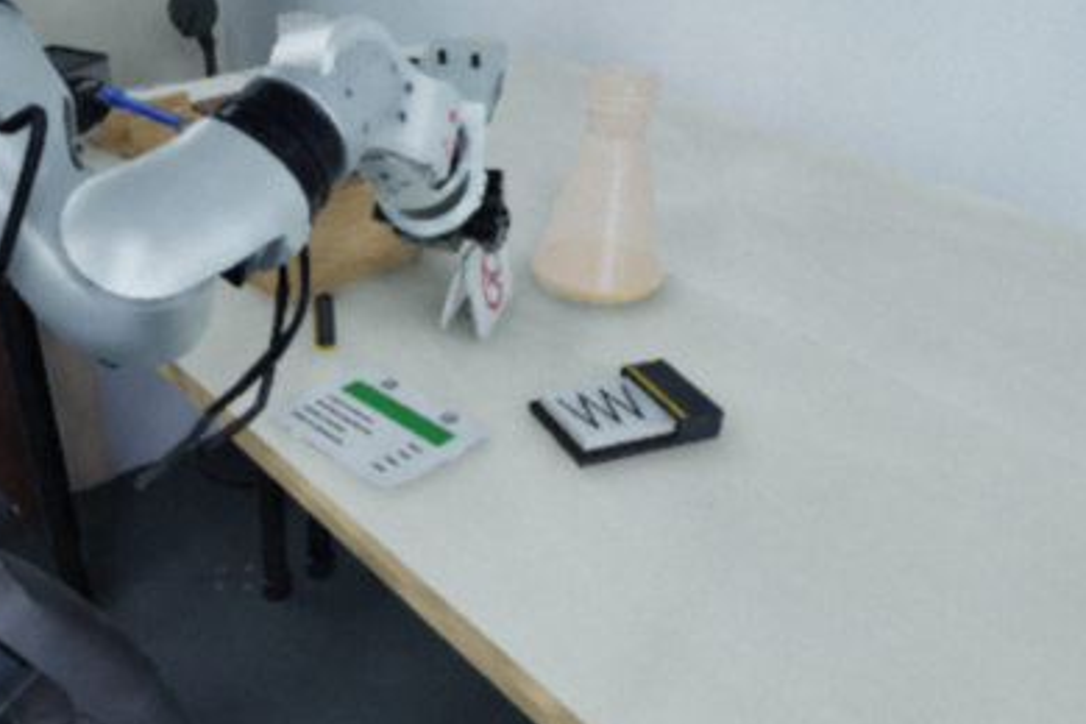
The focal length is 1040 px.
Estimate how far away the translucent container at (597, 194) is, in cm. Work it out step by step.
Real size ≈ 17.2 cm
Opposite edges: (597, 64), (597, 303)
Size in the image = 303 - 64 = 239 px
Depth = focal length * real size / size in the image = 1040 * 17.2 / 239 = 74.8 cm
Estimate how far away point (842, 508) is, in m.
0.599
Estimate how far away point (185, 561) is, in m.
1.739
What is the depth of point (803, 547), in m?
0.570
